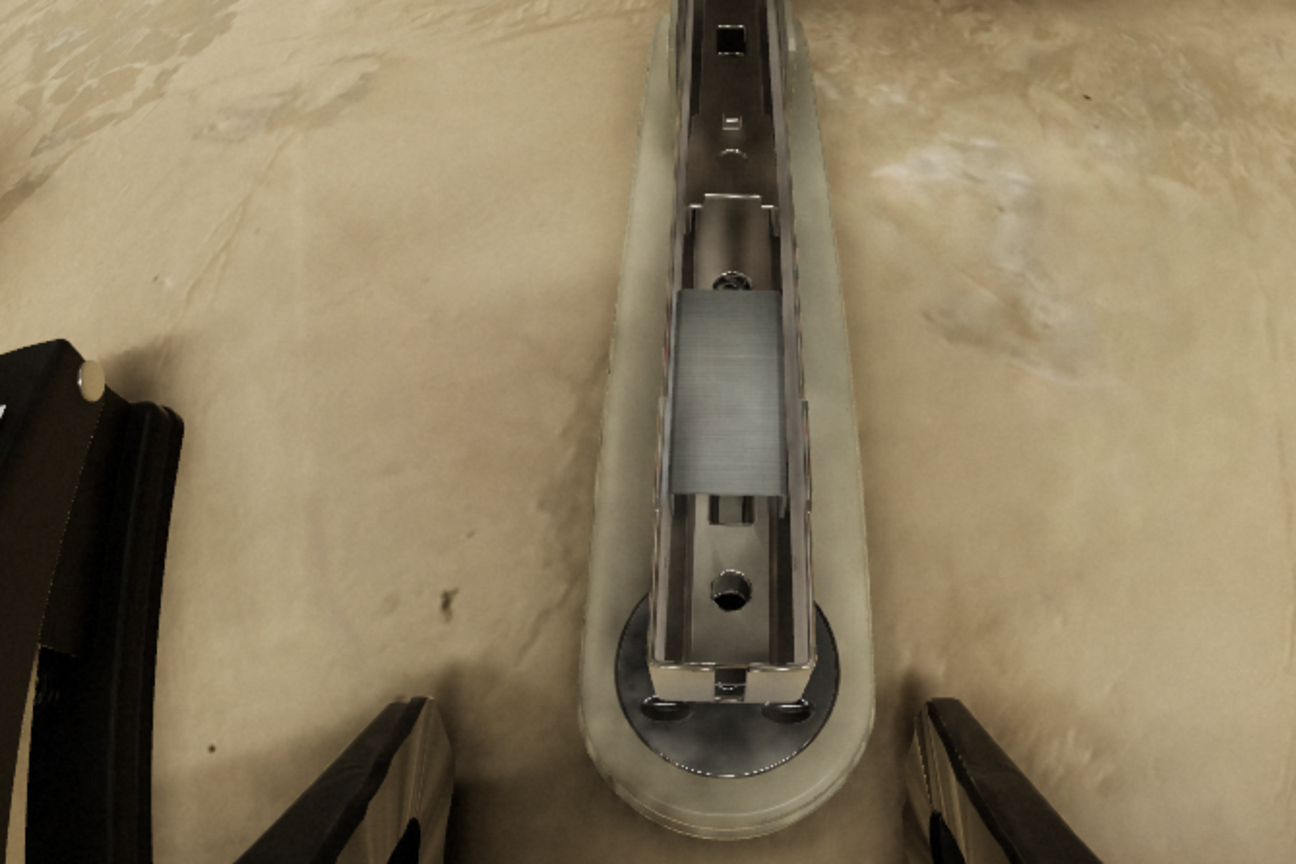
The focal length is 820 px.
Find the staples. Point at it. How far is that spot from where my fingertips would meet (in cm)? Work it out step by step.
Where the fingertips would meet: at (670, 745), depth ≈ 9.9 cm
Staples: at (711, 421), depth ≈ 9.0 cm
Forward = object depth - fingertip depth = 9.0 - 9.9 = -0.9 cm
Right of the fingertips ≈ 0.5 cm
Down from the fingertips ≈ -3.9 cm
Straight-line distance = √(forward² + right² + down²) = √((-0.9)² + 0.5² + (-3.9)²) = 4.0 cm
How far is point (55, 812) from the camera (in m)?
0.09
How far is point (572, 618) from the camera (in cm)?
11.2
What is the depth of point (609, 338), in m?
0.13
